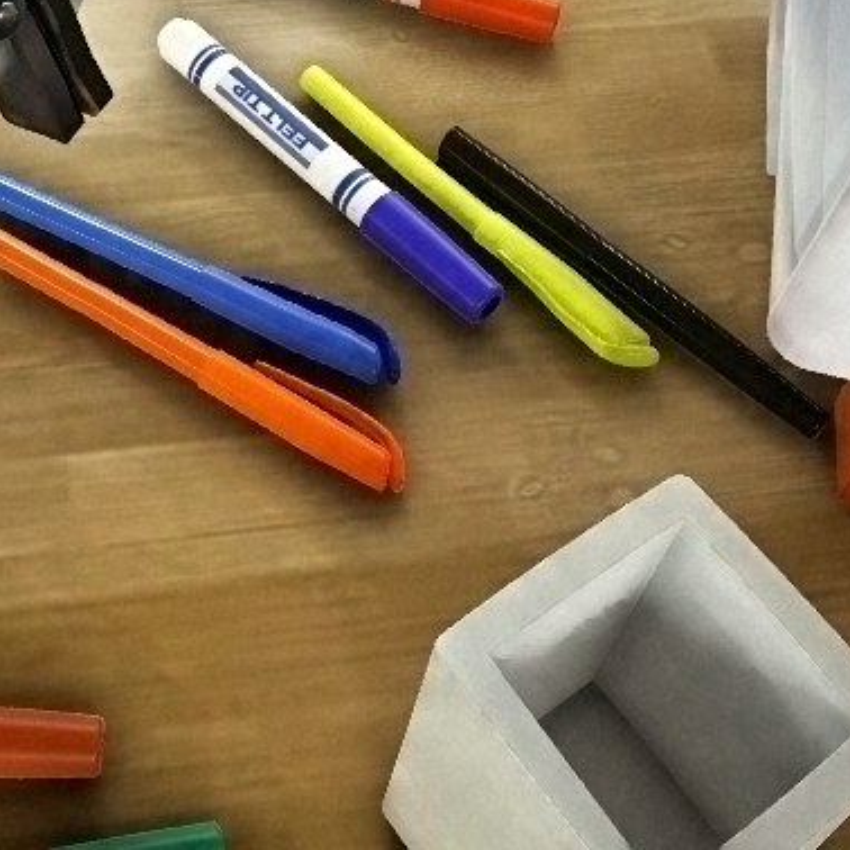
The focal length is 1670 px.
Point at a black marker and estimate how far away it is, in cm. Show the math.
Position in the image: (635, 282)
Opposite edges: (592, 254), (822, 427)
Size in pixels = sqrt((822 - 592)^2 + (427 - 254)^2) = 288 px
Real size: about 7.8 cm
Distance from the camera = focal length * real size / size in pixels = 1670 * 7.8 / 288 = 45.2 cm
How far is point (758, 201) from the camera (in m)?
0.51
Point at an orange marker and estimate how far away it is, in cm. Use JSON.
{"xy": [131, 327], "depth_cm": 45.1}
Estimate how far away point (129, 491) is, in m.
0.43
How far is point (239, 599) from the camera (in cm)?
41.7
